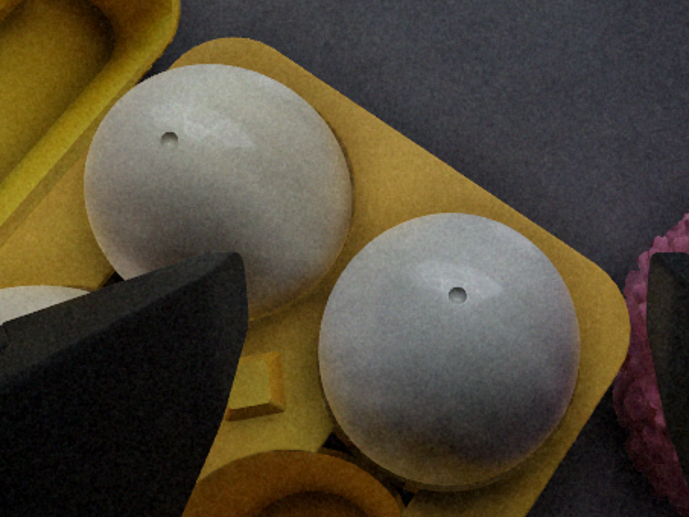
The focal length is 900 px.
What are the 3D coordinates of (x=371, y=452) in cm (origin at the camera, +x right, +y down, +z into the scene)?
(0.4, 2.8, 13.4)

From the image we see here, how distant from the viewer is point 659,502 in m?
0.161

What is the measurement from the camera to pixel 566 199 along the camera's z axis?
0.573 feet

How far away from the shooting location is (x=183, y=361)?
9.7 cm

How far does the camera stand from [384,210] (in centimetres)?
14.9

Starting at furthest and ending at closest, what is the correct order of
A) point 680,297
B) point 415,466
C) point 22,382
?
point 415,466, point 680,297, point 22,382

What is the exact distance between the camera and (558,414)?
0.130 m

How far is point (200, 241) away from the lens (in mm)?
129

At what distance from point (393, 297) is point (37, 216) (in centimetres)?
6.9

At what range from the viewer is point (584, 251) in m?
0.172

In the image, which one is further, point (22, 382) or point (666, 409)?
point (666, 409)

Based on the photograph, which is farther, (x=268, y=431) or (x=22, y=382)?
(x=268, y=431)

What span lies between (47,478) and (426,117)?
0.402 feet

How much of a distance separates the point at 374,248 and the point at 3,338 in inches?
2.31

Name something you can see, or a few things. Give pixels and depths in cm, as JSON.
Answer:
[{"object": "white egg", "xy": [487, 388], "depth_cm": 11.7}]

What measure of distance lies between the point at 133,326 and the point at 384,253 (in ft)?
0.153

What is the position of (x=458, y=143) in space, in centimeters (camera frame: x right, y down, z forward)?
(2.3, -2.3, 18.0)

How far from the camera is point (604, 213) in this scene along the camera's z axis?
173mm
